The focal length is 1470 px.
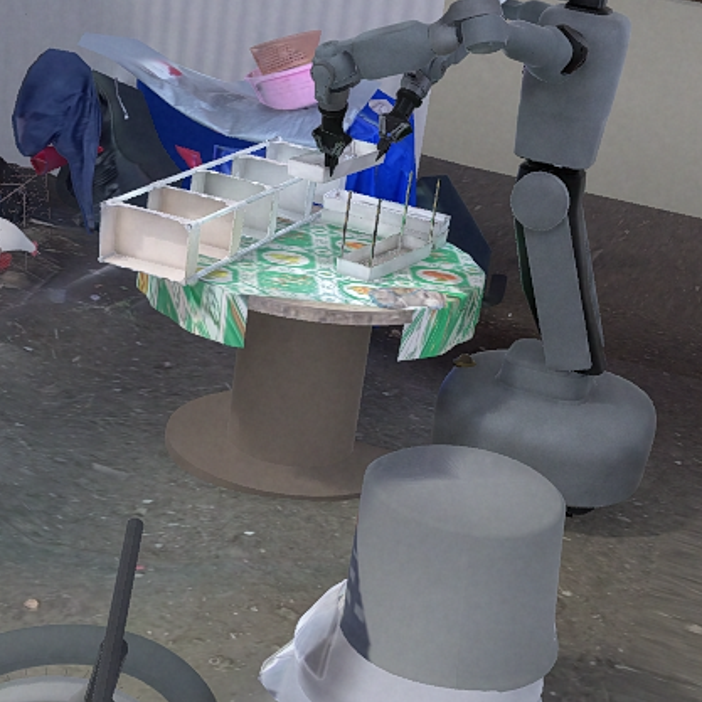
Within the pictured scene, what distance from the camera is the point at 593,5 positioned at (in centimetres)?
347.8

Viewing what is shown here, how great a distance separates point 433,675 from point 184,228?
1.296 meters

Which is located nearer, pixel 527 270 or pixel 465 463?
pixel 465 463

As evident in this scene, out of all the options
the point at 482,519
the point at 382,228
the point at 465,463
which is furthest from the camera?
the point at 382,228

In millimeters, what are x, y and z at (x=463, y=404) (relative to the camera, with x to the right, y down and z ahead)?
(284, 135, 3698)

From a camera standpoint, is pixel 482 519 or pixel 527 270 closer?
pixel 482 519

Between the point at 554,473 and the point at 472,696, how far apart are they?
1.135 m

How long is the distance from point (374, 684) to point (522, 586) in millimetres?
308

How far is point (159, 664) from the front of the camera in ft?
7.383

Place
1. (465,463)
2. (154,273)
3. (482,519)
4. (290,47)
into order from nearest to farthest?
(482,519) → (465,463) → (154,273) → (290,47)

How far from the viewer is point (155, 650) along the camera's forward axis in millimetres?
2251

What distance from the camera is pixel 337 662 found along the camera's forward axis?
260.9 centimetres

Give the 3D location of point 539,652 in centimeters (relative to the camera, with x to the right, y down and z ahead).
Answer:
(33.9, 54.2, 264.1)

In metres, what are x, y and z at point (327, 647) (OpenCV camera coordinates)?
(-0.042, 0.529, 2.640)

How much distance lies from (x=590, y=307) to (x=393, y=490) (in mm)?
1319

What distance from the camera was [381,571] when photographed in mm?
2576

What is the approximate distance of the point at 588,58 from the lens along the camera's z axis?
3441mm

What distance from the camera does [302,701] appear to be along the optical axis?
2656 millimetres

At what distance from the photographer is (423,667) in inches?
100.99

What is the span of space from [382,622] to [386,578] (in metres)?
0.081

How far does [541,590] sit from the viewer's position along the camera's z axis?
8.523 feet

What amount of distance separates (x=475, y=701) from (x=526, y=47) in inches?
55.83

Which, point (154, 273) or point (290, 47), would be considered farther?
point (290, 47)
